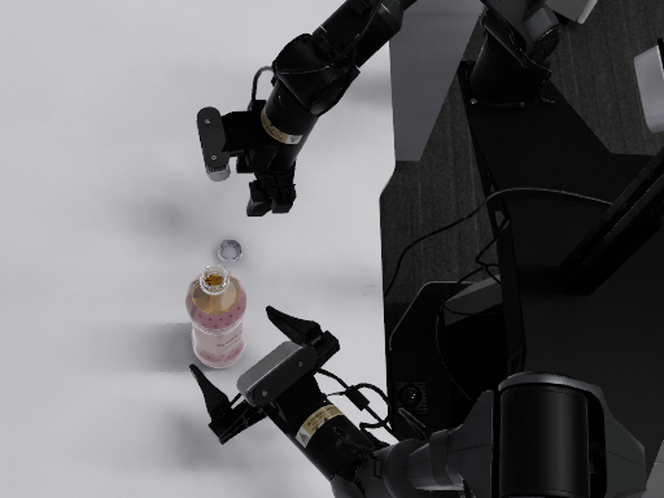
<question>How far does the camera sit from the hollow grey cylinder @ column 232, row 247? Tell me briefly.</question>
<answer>Roughly 41.7 in from the viewpoint.</answer>
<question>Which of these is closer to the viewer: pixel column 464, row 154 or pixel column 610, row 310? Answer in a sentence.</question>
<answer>I'd say pixel column 610, row 310.</answer>
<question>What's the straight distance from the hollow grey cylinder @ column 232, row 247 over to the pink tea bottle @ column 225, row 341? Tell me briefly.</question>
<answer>Roughly 7.4 in.</answer>
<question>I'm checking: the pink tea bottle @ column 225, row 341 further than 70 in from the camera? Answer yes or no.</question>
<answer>no</answer>
